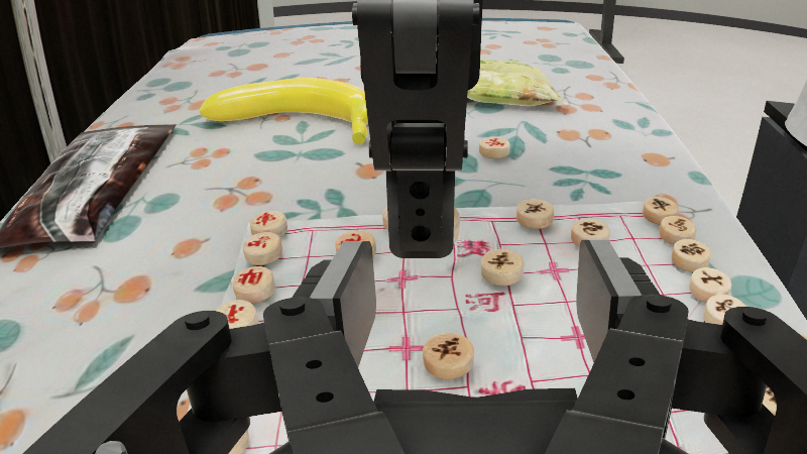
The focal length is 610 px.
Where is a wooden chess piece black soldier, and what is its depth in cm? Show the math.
Location: (444, 347)
Edges: (422, 356), (473, 356)
Apparent span = 473 - 422 = 51 px
True span ≈ 2.4 cm
Depth = focal length × true span / apparent span = 610 × 2.4 / 51 = 28.7 cm
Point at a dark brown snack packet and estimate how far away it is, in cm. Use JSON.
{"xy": [58, 198], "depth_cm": 38.9}
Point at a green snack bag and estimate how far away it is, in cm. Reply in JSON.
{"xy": [499, 83], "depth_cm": 55.9}
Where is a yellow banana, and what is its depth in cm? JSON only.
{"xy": [223, 109], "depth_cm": 52.5}
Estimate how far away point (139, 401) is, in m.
0.083
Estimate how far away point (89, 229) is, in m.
0.374
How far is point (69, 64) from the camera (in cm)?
63.5
